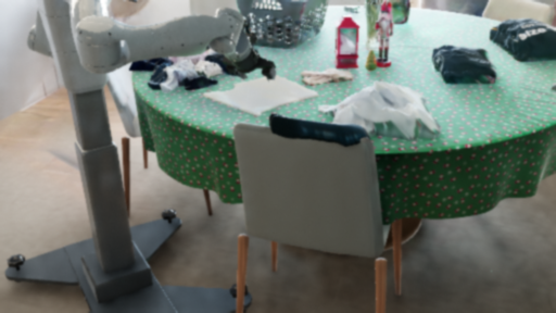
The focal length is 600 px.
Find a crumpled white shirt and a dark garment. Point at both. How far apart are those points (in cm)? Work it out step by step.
Crumpled white shirt: pixel (405, 115), depth ≈ 169.8 cm
Dark garment: pixel (286, 130), depth ≈ 155.2 cm
Gap across the image ≈ 34.6 cm
Depth gap = 169.8 - 155.2 = 14.6 cm
Distance = √(gap across the image² + depth gap²) = √(34.6² + 14.6²) = 37.6 cm
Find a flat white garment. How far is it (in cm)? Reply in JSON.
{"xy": [241, 97], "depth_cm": 202.7}
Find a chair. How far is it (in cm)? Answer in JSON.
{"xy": [317, 203], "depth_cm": 170.2}
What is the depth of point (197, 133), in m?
1.847
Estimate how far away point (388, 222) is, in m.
1.762
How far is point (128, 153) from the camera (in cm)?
263.8
